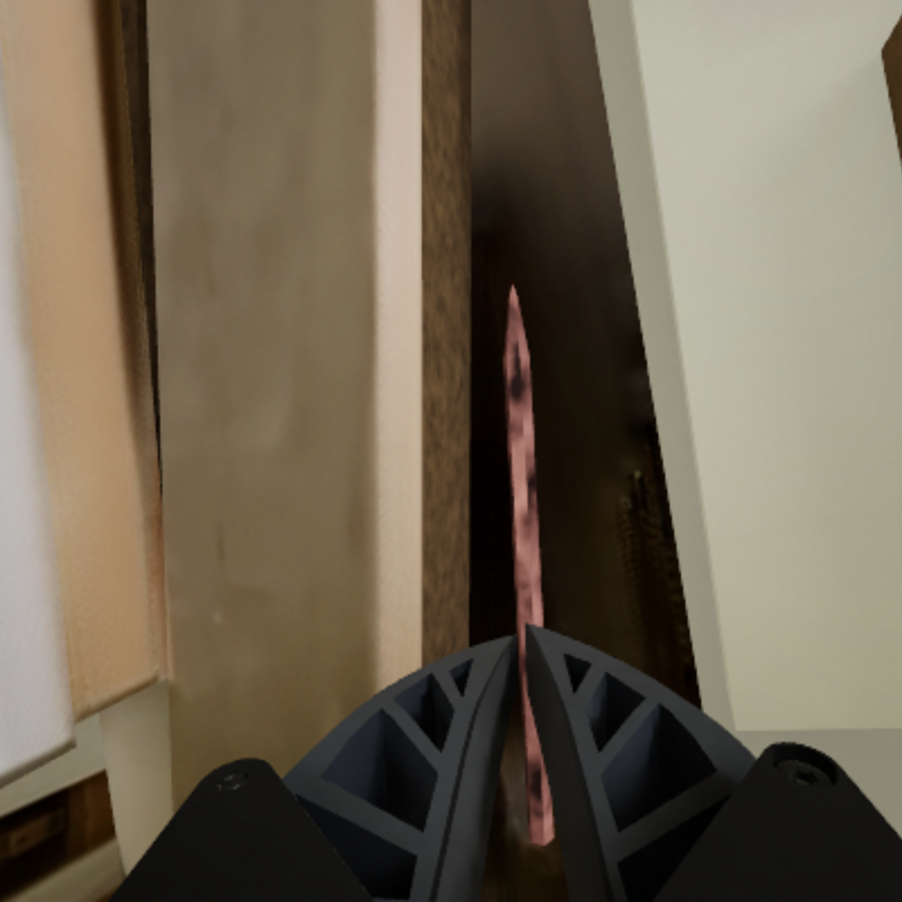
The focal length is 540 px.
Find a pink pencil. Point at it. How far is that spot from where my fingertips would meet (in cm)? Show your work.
Where the fingertips would meet: at (520, 657), depth ≈ 11.7 cm
Pink pencil: at (515, 449), depth ≈ 14.2 cm
Ahead = object depth - fingertip depth = 14.2 - 11.7 = 2.5 cm
Right of the fingertips ≈ -0.1 cm
Down from the fingertips ≈ -4.5 cm
Straight-line distance = sqrt(ahead^2 + right^2 + down^2) = sqrt(2.5^2 + (-0.1)^2 + (-4.5)^2) = 5.1 cm
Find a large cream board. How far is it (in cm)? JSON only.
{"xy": [752, 264], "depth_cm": 10.4}
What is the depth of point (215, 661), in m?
0.119
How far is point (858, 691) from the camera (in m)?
0.102
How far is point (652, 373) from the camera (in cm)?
12.6
